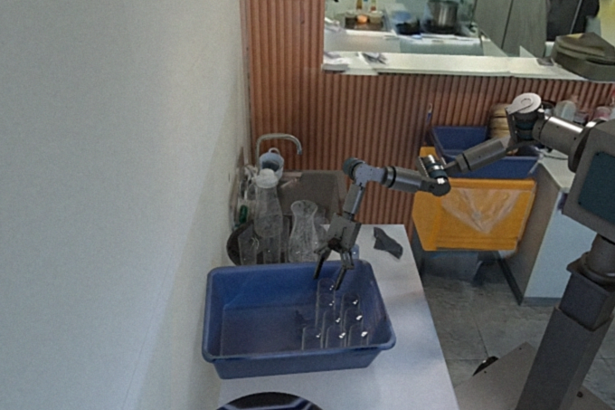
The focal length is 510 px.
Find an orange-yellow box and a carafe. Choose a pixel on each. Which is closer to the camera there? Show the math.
Orange-yellow box: pixel (479, 214), depth: about 274.5 cm
Carafe: pixel (264, 205), depth: about 186.8 cm
Comparison: 186.8 < 274.5
Closer: carafe
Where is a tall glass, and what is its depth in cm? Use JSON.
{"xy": [273, 248], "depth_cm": 175.9}
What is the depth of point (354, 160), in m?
1.522
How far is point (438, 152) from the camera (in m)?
2.740
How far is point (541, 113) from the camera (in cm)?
152.3
